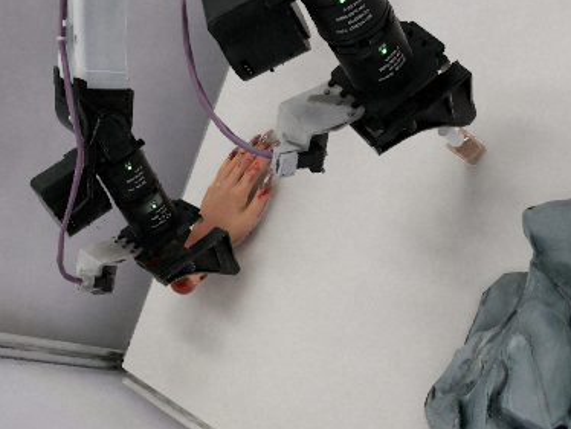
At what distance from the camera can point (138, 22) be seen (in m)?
1.005

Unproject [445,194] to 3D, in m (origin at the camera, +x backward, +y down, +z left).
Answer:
(-0.694, -0.020, -0.173)

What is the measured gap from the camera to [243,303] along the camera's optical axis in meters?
0.858

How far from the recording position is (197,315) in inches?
35.91

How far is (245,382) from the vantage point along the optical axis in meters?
0.815

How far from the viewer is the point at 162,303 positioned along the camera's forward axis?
0.973 meters

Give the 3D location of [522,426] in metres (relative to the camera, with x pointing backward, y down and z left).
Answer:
(-0.478, 0.163, -0.183)

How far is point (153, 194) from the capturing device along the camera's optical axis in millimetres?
783

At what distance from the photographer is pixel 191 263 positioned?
794mm

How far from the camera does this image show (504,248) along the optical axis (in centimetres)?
62.8

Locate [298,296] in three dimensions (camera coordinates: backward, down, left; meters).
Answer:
(-0.796, 0.102, -0.018)

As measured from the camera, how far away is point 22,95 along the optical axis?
3.009ft
